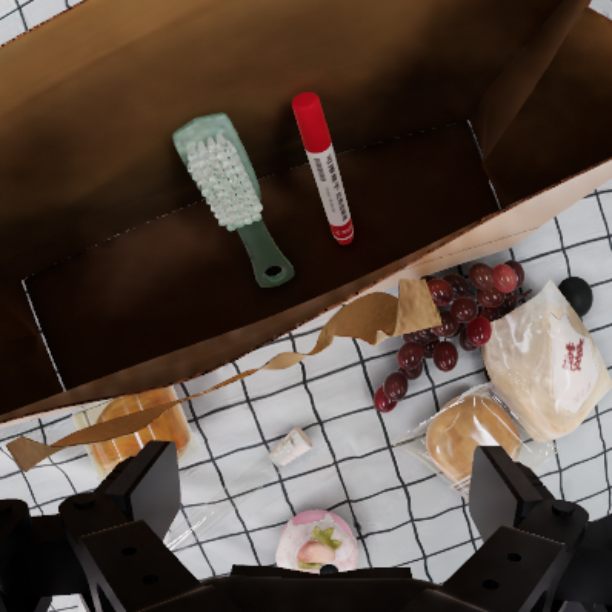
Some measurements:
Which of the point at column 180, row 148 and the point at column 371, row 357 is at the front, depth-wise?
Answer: point at column 180, row 148
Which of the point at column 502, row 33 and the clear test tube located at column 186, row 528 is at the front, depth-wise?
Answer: point at column 502, row 33
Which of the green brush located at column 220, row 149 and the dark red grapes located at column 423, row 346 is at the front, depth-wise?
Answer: green brush
